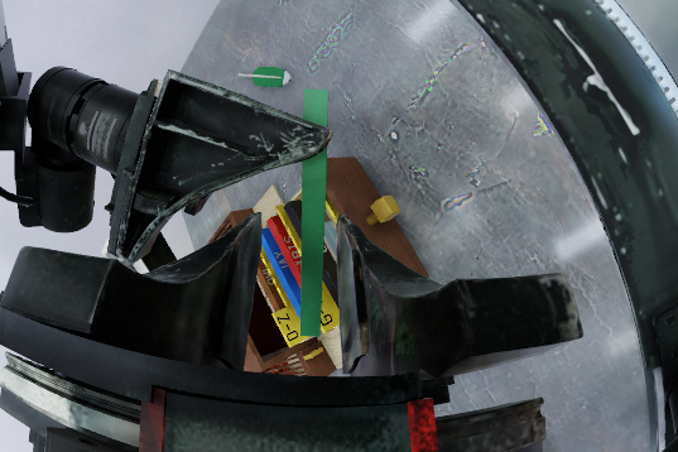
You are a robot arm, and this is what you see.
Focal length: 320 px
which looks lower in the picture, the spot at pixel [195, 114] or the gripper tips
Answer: the gripper tips
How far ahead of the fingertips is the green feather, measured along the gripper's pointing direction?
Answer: 35cm
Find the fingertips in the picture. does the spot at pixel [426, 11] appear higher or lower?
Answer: higher
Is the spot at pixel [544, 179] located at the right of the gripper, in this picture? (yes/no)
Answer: yes
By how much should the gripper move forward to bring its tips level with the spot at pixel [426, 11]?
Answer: 26cm
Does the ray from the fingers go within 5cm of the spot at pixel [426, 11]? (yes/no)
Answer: no
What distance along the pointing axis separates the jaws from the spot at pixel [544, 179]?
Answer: 8cm
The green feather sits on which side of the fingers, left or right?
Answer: left
